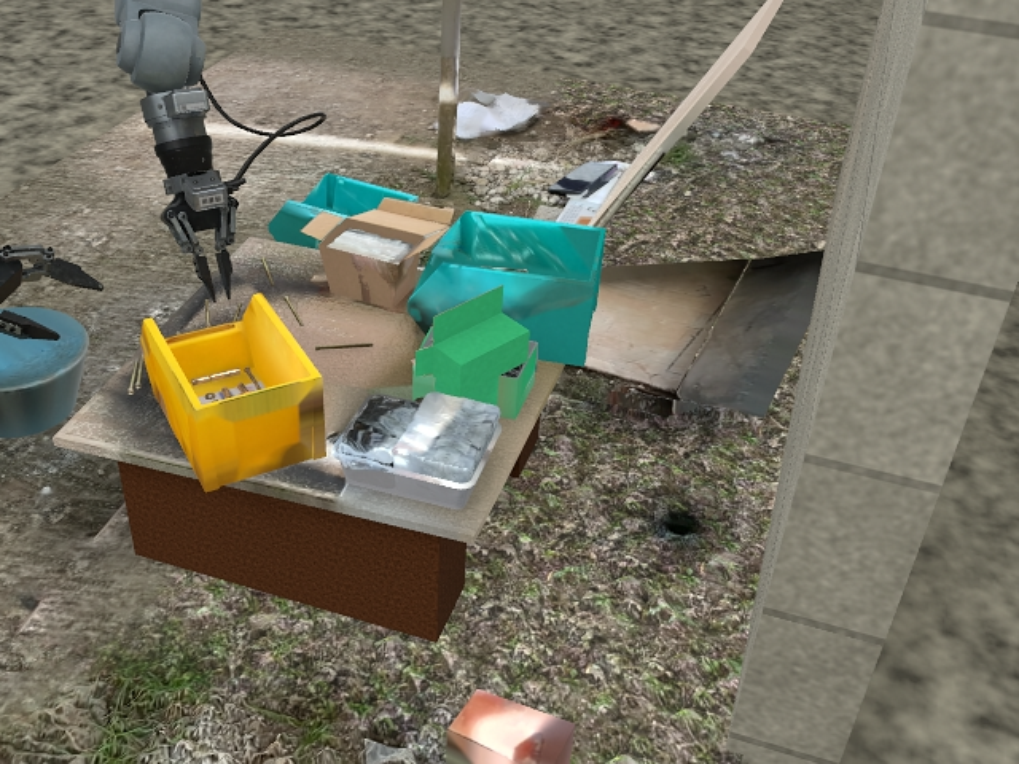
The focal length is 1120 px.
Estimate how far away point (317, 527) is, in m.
1.326
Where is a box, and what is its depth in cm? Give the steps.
Location: (484, 335)
Edge pixels: (415, 372), (514, 321)
Size in the image = √((514 − 415)² + (372 − 321)²) = 111 px
Physical size ≈ 13.5 cm
Distance from the camera = focal length × physical size / size in the image = 1120 × 13.5 / 111 = 136.2 cm
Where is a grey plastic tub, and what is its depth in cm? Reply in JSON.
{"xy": [424, 487], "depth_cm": 123.0}
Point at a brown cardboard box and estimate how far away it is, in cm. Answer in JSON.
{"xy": [370, 280], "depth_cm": 155.3}
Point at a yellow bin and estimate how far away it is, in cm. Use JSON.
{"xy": [210, 432], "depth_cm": 120.2}
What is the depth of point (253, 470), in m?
1.263
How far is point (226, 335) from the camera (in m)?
1.418
